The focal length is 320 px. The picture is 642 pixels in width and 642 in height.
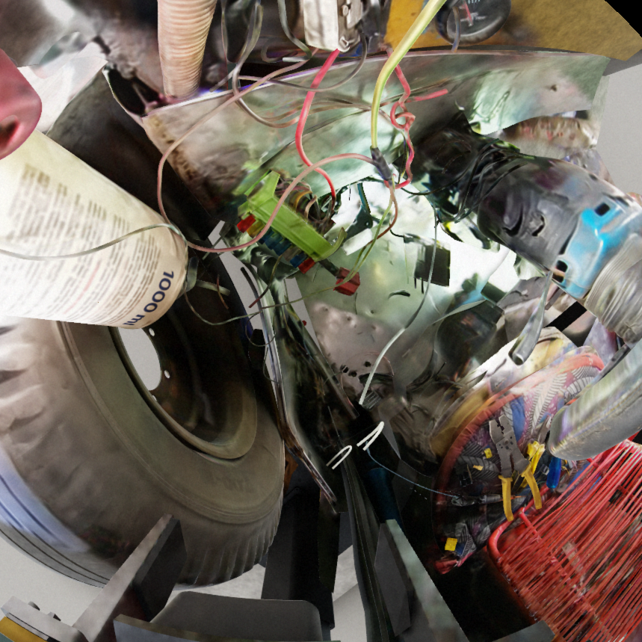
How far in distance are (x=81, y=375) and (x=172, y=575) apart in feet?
0.49

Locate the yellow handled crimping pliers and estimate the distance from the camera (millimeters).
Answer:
[504, 441], 452 millimeters

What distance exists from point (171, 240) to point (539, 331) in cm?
28.2

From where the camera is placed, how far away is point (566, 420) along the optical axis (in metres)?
0.18

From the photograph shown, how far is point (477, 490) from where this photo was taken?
0.47 meters

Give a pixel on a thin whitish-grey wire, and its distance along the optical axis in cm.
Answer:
(389, 344), 32.3 cm

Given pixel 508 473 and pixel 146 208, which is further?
pixel 508 473

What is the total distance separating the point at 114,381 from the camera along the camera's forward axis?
212 mm

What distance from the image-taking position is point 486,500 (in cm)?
45.5

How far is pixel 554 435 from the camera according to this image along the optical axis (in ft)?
0.66

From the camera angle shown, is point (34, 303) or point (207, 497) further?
point (207, 497)

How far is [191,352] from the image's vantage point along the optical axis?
609 mm

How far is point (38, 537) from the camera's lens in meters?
0.12

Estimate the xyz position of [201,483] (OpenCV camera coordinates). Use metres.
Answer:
(-0.115, 0.157, 0.262)

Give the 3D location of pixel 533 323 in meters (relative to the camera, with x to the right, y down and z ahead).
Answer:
(0.175, -0.001, 0.220)

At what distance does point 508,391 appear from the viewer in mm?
497

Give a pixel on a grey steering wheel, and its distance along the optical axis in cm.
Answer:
[638,397], 11.1 cm

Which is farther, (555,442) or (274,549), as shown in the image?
(274,549)

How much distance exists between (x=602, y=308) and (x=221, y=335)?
2.089 feet

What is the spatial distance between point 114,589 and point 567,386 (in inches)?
26.75
